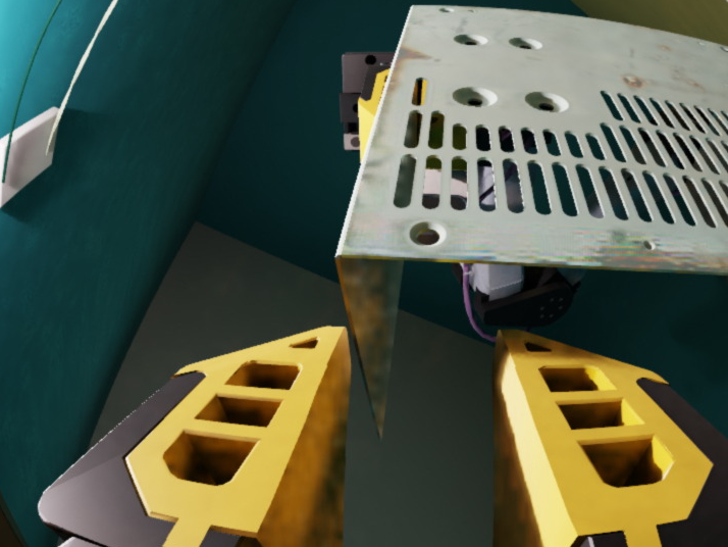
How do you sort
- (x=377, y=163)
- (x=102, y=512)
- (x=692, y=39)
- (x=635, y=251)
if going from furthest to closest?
(x=692, y=39) → (x=377, y=163) → (x=635, y=251) → (x=102, y=512)

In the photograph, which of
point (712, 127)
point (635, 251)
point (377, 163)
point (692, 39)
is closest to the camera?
point (635, 251)

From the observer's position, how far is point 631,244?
6.6 cm

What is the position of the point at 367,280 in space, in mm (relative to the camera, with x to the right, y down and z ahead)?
(1, 1, 100)

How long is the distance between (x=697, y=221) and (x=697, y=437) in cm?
4.4

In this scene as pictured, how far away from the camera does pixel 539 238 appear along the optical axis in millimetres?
69

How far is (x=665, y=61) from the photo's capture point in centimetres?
11.8

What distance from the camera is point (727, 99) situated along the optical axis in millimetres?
101

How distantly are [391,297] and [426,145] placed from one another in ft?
0.21

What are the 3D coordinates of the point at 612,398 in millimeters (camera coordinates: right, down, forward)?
(36, 19, 58)

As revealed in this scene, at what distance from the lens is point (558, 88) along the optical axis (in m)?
0.10

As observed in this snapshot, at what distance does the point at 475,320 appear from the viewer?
511 mm

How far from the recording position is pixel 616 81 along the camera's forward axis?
10.7 cm

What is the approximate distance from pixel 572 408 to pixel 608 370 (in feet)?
0.04

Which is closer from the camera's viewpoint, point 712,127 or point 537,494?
point 537,494

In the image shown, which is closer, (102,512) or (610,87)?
(102,512)

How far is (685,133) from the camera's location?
0.09m

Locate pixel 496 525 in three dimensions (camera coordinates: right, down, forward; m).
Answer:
(0.025, 0.050, 0.077)

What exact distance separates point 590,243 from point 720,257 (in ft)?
0.09

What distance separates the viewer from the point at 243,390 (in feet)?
0.22

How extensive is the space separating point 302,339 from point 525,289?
1.487 ft

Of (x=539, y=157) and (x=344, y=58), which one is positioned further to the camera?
(x=344, y=58)
